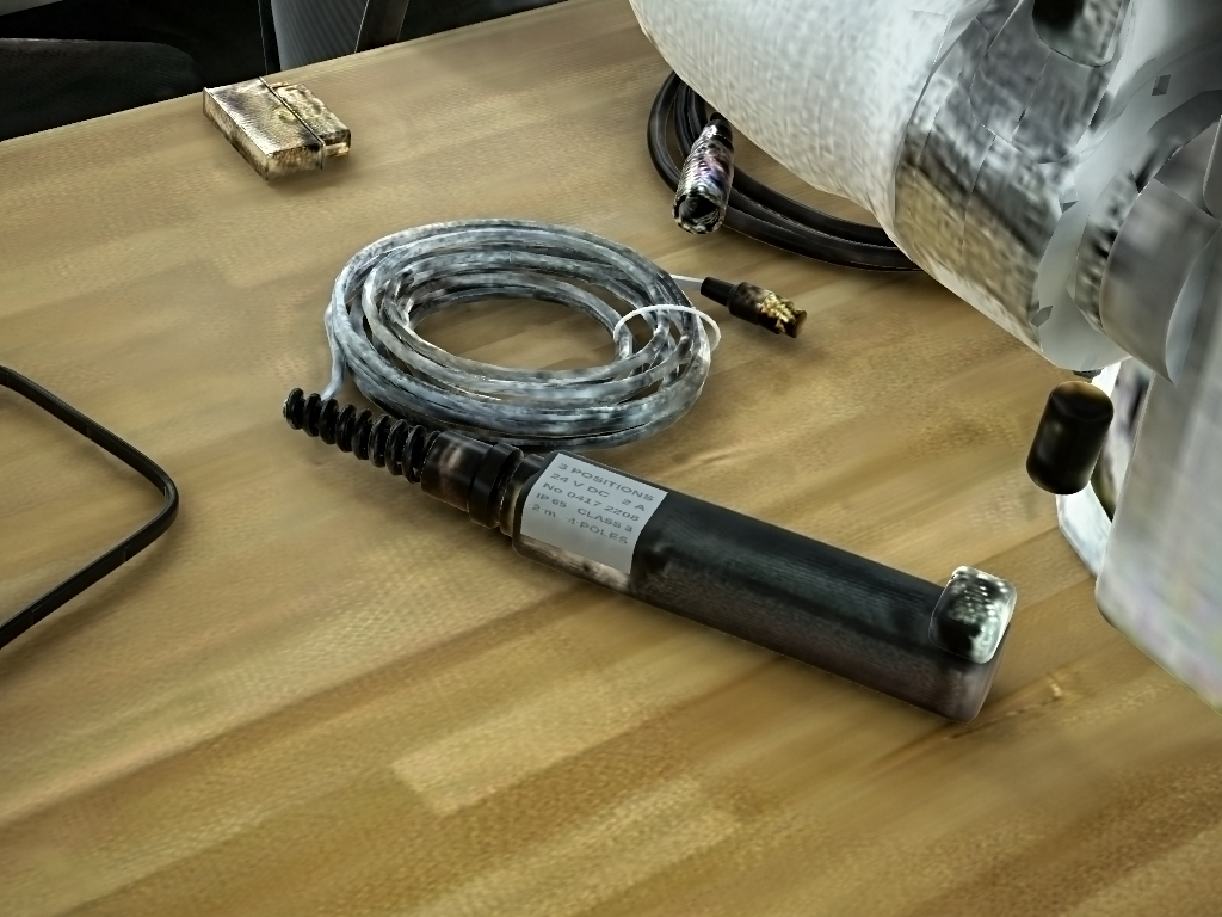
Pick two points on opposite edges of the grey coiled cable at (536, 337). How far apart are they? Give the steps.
Real size: about 14.6 cm
Endpoints: (331, 296), (707, 372)
Size in pixels = sqrt((707 - 331)^2 + (372 - 296)^2) = 384 px
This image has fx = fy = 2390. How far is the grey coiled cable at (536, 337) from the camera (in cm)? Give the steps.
Depth = focal length * real size / size in pixels = 2390 * 14.6 / 384 = 90.9 cm
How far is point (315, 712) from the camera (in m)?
0.762
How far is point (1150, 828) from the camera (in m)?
0.762
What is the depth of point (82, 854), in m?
0.703
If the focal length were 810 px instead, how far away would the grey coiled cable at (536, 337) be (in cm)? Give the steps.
Depth = focal length * real size / size in pixels = 810 * 14.6 / 384 = 30.8 cm
